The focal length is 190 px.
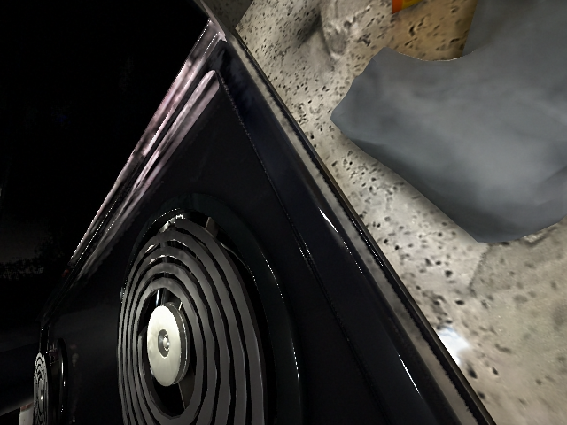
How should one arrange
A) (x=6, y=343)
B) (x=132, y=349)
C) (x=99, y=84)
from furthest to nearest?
1. (x=6, y=343)
2. (x=132, y=349)
3. (x=99, y=84)

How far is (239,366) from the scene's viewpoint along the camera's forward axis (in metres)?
0.095

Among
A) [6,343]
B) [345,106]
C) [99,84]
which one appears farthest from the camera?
[6,343]

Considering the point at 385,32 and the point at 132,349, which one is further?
the point at 132,349

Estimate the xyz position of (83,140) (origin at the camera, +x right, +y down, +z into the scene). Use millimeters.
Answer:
(-183, -66, 172)

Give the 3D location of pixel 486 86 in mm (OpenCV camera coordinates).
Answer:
(83, -51, 76)

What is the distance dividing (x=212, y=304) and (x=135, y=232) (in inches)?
6.95

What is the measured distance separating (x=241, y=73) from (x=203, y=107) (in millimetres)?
58

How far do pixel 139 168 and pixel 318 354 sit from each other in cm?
24.3

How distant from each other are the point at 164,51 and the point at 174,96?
0.033 m

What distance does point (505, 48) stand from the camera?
0.074 m

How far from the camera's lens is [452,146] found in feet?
0.272

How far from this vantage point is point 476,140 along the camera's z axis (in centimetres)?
7.8

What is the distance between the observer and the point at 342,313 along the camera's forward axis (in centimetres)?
7.3

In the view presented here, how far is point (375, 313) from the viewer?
0.067 metres

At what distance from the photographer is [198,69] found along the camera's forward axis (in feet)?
0.516

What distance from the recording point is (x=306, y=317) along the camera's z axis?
9.3 cm

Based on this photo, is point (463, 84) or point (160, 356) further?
point (160, 356)

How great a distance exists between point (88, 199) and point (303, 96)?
276mm

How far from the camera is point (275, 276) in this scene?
0.100 metres

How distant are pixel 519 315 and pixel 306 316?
0.098 meters

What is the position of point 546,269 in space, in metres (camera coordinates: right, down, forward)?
(0.117, 0.026, 0.084)

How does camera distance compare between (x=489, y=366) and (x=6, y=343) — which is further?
(x=6, y=343)
